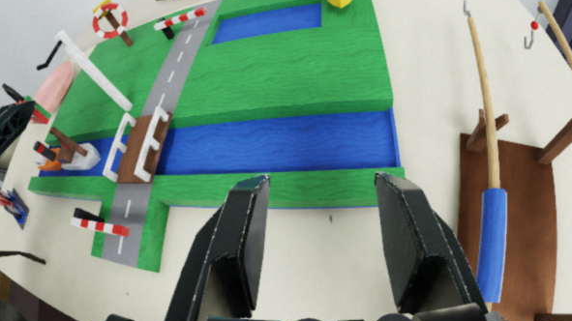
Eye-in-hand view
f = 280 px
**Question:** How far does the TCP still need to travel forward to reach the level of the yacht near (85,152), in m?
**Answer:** 0.175 metres from the fingertips.

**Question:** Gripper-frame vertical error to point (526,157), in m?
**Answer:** For the arm to point straight at point (526,157), its up/down shift in the gripper frame is 0.047 metres down.

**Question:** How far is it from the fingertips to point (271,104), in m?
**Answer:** Around 0.179 metres, I'd say.

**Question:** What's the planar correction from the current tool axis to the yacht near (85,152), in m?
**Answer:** Go 0.322 metres to the left and 0.083 metres down.

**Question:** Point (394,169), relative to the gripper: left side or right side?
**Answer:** Should be right.

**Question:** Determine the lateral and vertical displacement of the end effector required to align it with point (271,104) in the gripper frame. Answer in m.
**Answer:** In the gripper's frame, pointing the fingers straight at point (271,104) calls for a shift of 0.043 metres to the left and 0.028 metres down.

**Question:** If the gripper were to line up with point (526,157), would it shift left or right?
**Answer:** Should be right.

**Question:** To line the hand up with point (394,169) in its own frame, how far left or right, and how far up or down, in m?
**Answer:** The sideways and vertical offset from the gripper's axis to point (394,169) is 0.065 metres to the right and 0.056 metres down.

